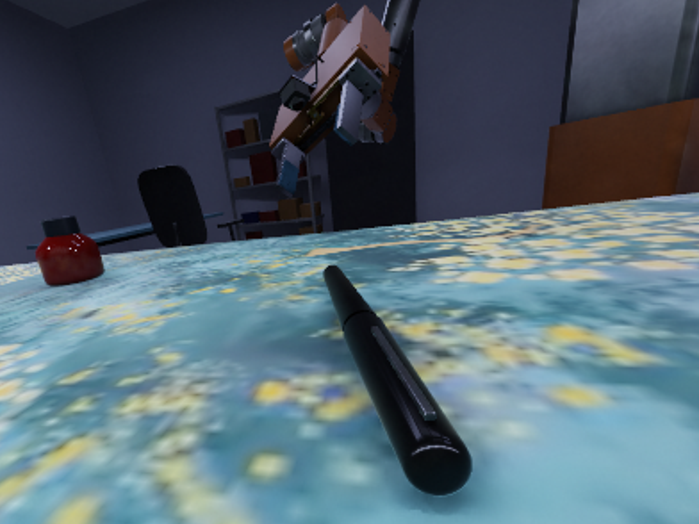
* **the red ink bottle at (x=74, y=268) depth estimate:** 9 in
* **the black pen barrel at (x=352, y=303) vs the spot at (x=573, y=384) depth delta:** 1 in
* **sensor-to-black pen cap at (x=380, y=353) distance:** 3 in
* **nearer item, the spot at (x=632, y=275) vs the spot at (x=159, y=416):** The spot at (x=159, y=416)
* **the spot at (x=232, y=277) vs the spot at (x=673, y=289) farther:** The spot at (x=232, y=277)
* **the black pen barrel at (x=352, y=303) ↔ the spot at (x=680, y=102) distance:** 22 in
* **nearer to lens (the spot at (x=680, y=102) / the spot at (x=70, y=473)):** The spot at (x=70, y=473)
